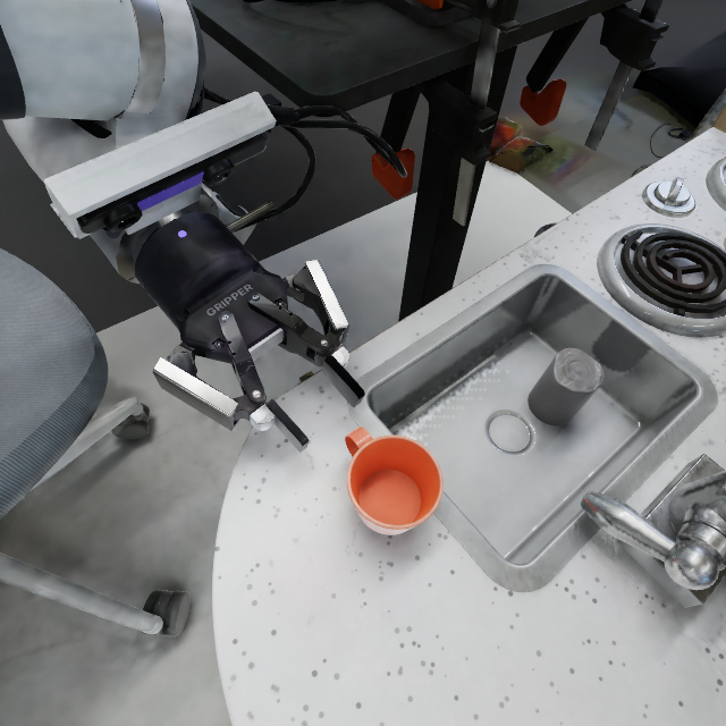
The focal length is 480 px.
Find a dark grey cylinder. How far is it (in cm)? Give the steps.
Position in the image: (563, 394)
Opposite edges: (539, 419), (589, 355)
Size in the image = √((589 - 539)² + (419 - 355)²) = 81 px
Actual size ≈ 7.1 cm
Distance = focal length × actual size / size in the image = 480 × 7.1 / 81 = 42.1 cm
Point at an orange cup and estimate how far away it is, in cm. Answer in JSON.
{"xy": [403, 496], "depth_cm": 32.3}
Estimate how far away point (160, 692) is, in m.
0.72
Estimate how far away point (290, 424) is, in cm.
30.8
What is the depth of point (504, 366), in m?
0.47
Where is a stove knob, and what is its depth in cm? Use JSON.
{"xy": [677, 193], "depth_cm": 49.4}
